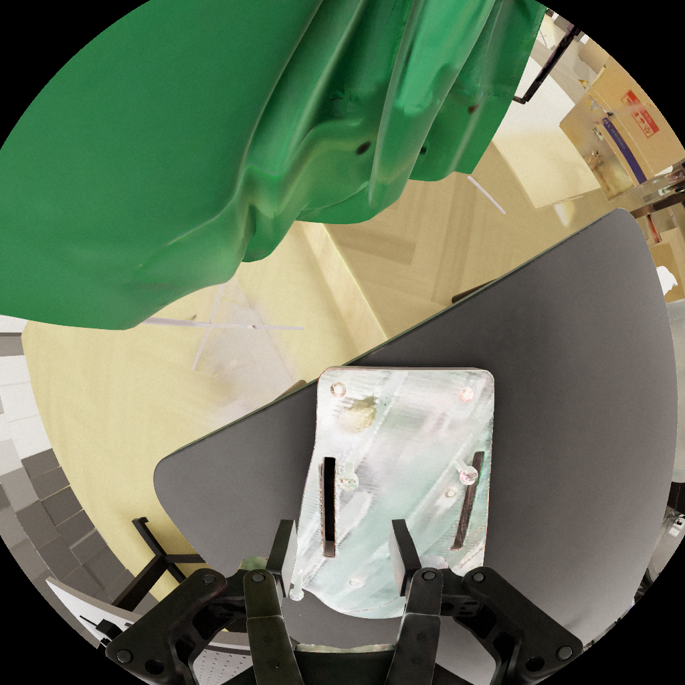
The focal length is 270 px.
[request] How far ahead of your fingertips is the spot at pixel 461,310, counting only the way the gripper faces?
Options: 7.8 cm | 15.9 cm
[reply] 7.8 cm
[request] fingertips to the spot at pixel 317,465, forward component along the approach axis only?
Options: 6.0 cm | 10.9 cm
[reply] 6.0 cm
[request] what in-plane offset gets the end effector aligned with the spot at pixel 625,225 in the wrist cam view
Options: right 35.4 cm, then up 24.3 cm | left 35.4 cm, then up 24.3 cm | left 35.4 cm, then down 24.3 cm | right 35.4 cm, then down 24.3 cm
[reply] right 35.4 cm, then up 24.3 cm
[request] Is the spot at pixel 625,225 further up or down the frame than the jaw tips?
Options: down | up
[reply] up
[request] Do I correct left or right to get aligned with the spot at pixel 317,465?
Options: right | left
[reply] left
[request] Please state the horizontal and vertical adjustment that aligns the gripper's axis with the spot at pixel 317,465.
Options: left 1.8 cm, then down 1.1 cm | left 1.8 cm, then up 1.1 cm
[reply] left 1.8 cm, then up 1.1 cm
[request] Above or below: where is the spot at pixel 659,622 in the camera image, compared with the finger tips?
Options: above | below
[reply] below
